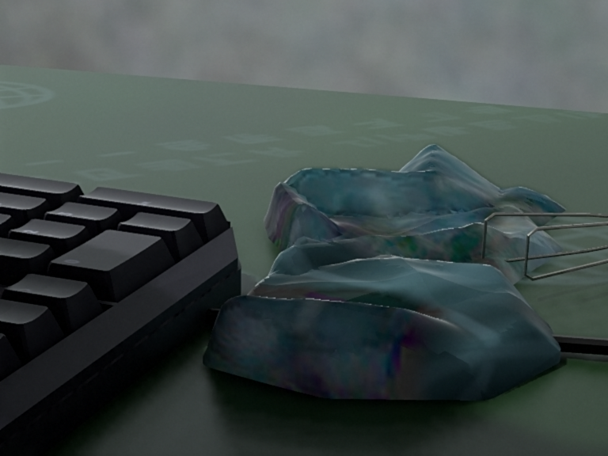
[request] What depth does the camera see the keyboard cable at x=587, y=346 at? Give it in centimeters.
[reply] Close to 36.8 cm.
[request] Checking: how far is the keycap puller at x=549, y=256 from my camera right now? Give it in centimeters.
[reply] Around 43.6 cm.
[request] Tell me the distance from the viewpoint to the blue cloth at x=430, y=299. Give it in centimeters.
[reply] It's roughly 37.2 cm from the lens.
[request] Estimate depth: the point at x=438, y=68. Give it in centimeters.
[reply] 232.2 cm from the camera.
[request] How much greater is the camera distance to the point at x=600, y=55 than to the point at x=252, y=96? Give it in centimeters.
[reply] Around 154.1 cm, I think.
